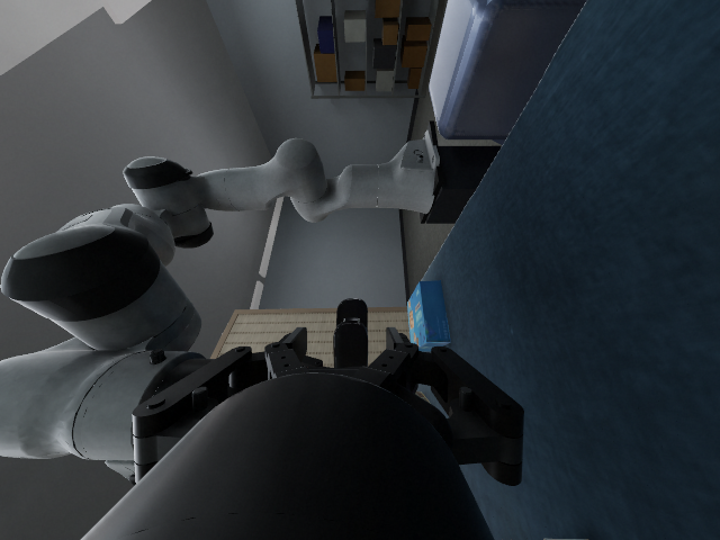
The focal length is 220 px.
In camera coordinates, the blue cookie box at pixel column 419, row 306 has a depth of 51.0 centimetres.
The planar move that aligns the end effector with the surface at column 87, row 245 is 22.9 centimetres left and 7.6 centimetres up.
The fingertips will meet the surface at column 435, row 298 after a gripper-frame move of 18.0 centimetres right, 2.2 centimetres down and 31.0 centimetres forward.
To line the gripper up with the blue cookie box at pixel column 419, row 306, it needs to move 14.8 centimetres right.
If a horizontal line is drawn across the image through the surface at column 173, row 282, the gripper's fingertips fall below it.
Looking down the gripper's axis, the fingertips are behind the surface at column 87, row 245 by 1.9 centimetres.
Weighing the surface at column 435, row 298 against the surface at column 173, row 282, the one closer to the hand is the surface at column 173, row 282.
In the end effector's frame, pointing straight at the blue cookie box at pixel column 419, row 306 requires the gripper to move down.
